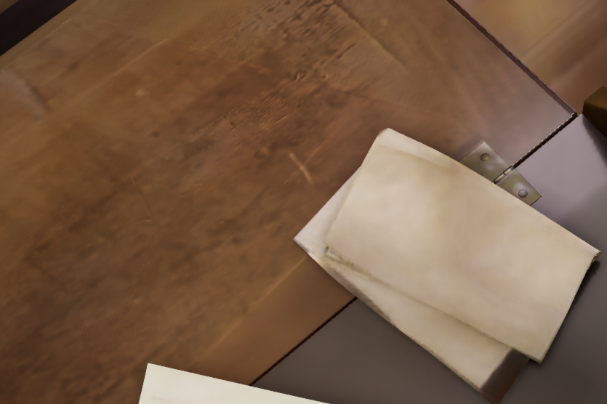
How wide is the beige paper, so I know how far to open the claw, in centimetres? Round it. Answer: Approximately 12 cm.
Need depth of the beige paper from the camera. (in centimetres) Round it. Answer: Approximately 98 cm.
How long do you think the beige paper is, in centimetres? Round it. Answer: Approximately 18 cm.
